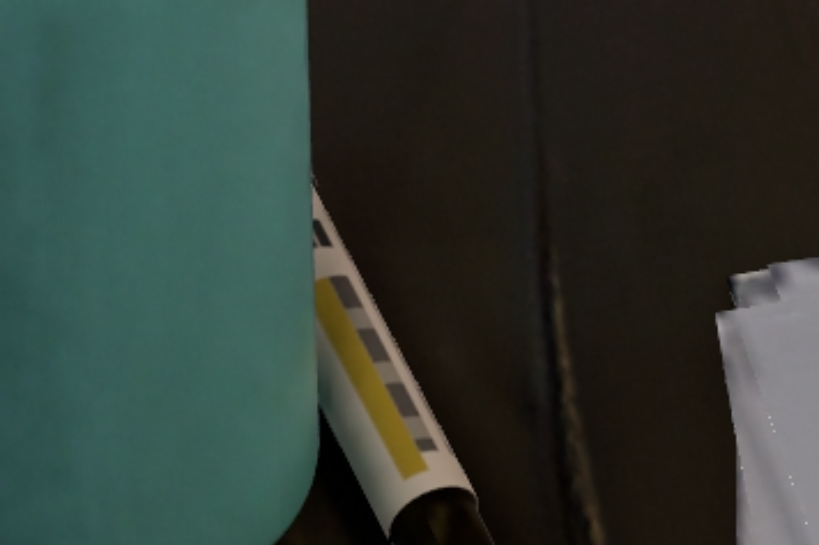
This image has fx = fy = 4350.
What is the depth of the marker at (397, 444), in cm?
75.5
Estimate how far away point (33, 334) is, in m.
0.67
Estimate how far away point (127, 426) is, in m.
0.69
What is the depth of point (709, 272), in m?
0.77
